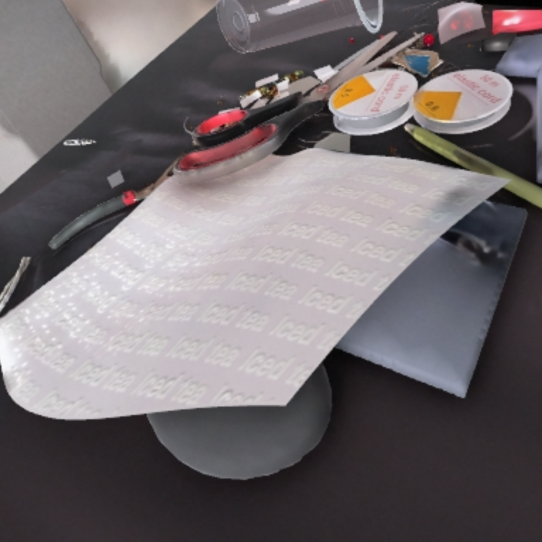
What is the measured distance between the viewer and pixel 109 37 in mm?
1256

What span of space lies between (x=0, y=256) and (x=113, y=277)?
0.131 metres

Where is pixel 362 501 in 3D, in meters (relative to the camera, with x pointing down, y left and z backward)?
(0.080, -0.033, -0.163)

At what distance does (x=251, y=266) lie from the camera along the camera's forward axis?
21.2 centimetres

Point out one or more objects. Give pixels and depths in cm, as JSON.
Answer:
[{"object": "clear plastic cup", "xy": [257, 19], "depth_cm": 40.6}, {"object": "black handled scissors", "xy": [295, 110], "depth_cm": 32.0}, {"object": "elastic cord spool", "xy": [455, 100], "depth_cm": 27.5}, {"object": "off-white patterned sheet", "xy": [205, 284], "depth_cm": 22.3}]

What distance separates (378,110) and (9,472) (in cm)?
28.0

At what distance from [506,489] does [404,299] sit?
7.9 centimetres

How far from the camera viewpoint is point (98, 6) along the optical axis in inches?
46.78

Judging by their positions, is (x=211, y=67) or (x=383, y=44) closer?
(x=383, y=44)

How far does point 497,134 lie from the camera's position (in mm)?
258

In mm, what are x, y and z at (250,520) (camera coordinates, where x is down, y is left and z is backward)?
(90, 6, -174)

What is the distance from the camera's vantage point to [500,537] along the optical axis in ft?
0.466

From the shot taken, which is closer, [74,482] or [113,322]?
[74,482]

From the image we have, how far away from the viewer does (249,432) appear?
0.560 ft

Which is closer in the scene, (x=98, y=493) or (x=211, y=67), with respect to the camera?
(x=98, y=493)

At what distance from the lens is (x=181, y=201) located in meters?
0.305

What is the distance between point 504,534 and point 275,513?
0.078 meters

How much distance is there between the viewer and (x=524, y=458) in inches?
5.98
